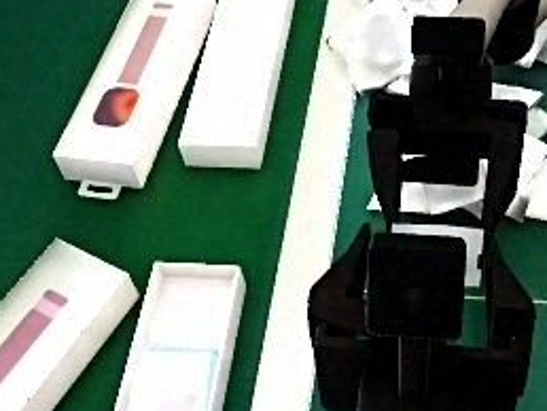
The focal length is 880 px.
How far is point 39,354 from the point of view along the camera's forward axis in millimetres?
672

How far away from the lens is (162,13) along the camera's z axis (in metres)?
0.87

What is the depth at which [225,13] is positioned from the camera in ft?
2.93

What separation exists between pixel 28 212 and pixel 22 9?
0.28 m

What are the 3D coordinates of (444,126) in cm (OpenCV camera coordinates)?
(10.7, -5.0, 54.6)

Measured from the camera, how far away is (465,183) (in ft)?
1.95

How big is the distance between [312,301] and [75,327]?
285mm

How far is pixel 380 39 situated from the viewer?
81.3 cm

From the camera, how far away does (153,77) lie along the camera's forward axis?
0.82m

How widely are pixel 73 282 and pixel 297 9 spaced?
37.6 cm

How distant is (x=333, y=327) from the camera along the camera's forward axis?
45.0 centimetres

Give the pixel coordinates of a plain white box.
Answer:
(246, 85)

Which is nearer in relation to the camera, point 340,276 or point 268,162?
point 340,276

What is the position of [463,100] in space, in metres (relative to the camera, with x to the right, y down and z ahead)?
(0.121, -0.067, 0.553)

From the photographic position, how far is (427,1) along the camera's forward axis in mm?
851

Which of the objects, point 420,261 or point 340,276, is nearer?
point 420,261

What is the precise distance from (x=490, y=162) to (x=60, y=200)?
0.42 meters
